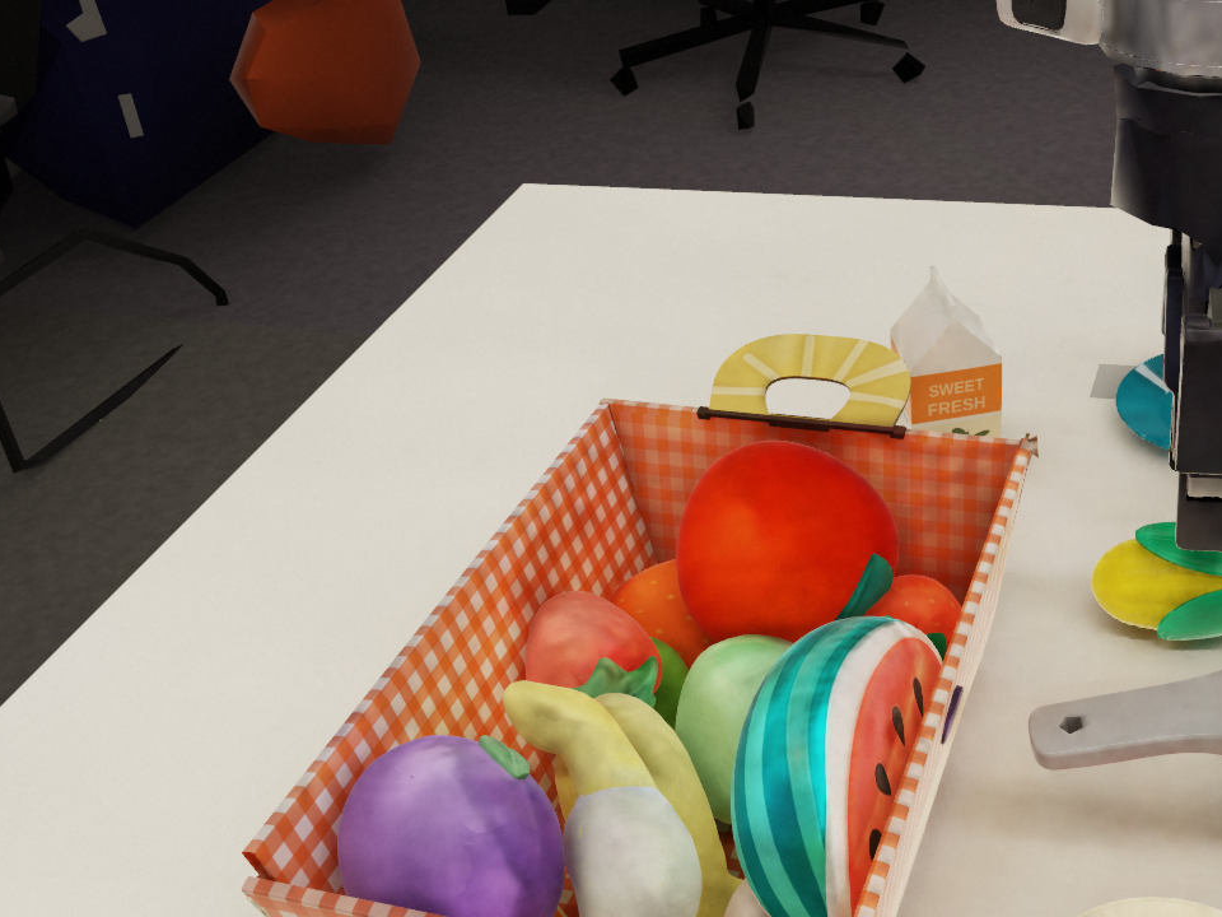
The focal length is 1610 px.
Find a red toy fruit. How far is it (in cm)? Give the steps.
Position in the image: (746, 534)
Edges: (677, 541), (898, 541)
Apparent size = 898 - 677 = 221 px
Physical size ≈ 8.0 cm
Depth = focal length × physical size / apparent size = 1610 × 8.0 / 221 = 58.3 cm
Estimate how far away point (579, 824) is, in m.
0.48
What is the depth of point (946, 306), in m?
0.68
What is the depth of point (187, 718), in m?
0.67
